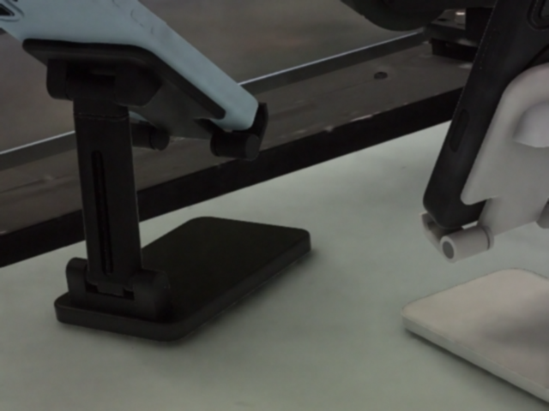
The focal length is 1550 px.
Q: When you look at this picture and think about how far things are from the camera, which would you say is nearer, the black phone stand at [190, 282] or the spot at pixel [149, 208]? Reply in plain English.
A: Going with the black phone stand at [190, 282].
Q: In terms of distance from the camera, by what margin does the spot at pixel [257, 157] exceed the spot at pixel [396, 8]? Reply in plain English.
A: 132 millimetres more distance.
Q: Let me know the depth of the spot at pixel [364, 111]. Reply in plain English.
A: Its depth is about 933 millimetres.
Q: how far away is the spot at pixel [481, 294] from the camera in this shot
Reply in plain English.
A: I'd say 647 millimetres.
